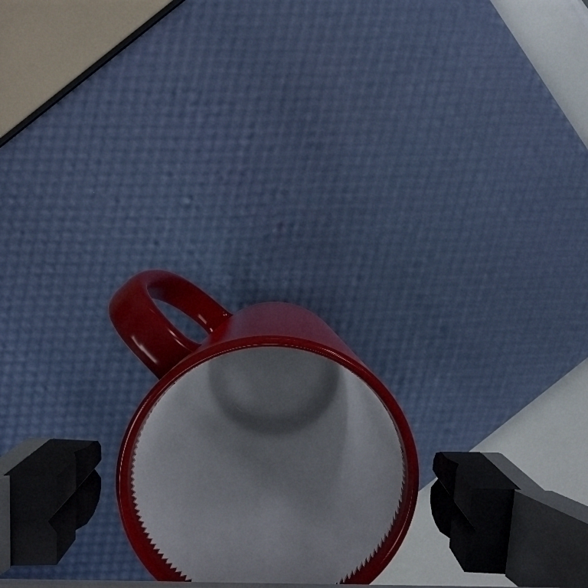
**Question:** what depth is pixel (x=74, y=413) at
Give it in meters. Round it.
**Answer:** Relative to the camera, pixel (x=74, y=413) sits at a depth of 0.18 m.

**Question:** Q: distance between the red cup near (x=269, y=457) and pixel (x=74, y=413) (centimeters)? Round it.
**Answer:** Measured in 3D, the distance from the red cup near (x=269, y=457) to pixel (x=74, y=413) is 10 cm.

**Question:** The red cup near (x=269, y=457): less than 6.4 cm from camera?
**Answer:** No

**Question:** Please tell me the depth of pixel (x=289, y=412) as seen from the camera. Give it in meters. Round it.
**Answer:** The distance between the lens and pixel (x=289, y=412) is 0.18 m.

